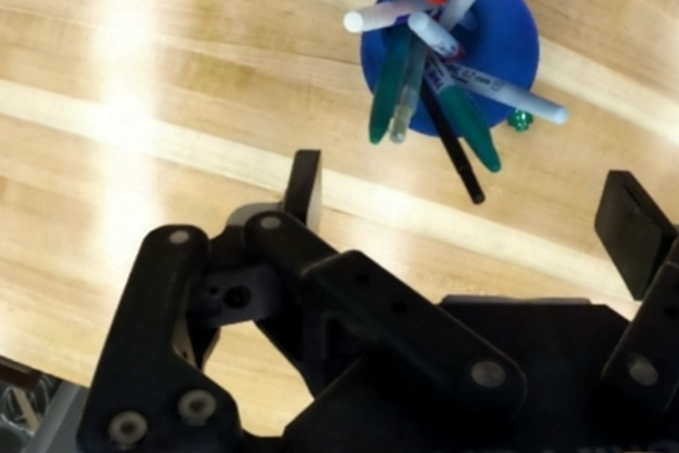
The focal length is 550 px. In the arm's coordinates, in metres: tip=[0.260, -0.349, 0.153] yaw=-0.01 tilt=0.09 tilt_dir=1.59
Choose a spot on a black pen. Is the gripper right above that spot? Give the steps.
Black pen: at (445, 131)
Going straight down, the gripper lands at: (425, 87)
Error right in the image ~ 0.007 m
Error up in the image ~ -0.013 m
Image right, in the arm's axes = (cos(yaw), sin(yaw)) = (cos(-0.01), sin(-0.01)) = (1.000, -0.010)
Image up, in the arm's axes = (-sin(yaw), cos(yaw)) = (0.010, 1.000)
Move = error right * image right + error up * image up = 0.007 * (1.000, -0.010) + (-0.013) * (0.010, 1.000) = (0.007, -0.013) m
Goal = tip + move = (0.260, -0.349) + (0.007, -0.013) = (0.267, -0.362) m
Distance to move = sqrt(0.007**2 + (-0.013)**2) = 0.015 m
Lined up (within 0.02 m)? 0.015 < 0.02, so yes
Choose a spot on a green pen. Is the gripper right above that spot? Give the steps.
Green pen: at (395, 46)
Going straight down, the gripper lands at: (425, 87)
Error right in the image ~ -0.016 m
Error up in the image ~ 0.020 m
Image right, in the arm's axes = (cos(yaw), sin(yaw)) = (cos(-0.01), sin(-0.01)) = (1.000, -0.010)
Image up, in the arm's axes = (-sin(yaw), cos(yaw)) = (0.010, 1.000)
Move = error right * image right + error up * image up = -0.016 * (1.000, -0.010) + 0.020 * (0.010, 1.000) = (-0.016, 0.020) m
Goal = tip + move = (0.260, -0.349) + (-0.016, 0.020) = (0.244, -0.329) m
Distance to move = sqrt((-0.016)**2 + 0.020**2) = 0.026 m
Lined up (within 0.02 m)? 0.026 >= 0.02, so no
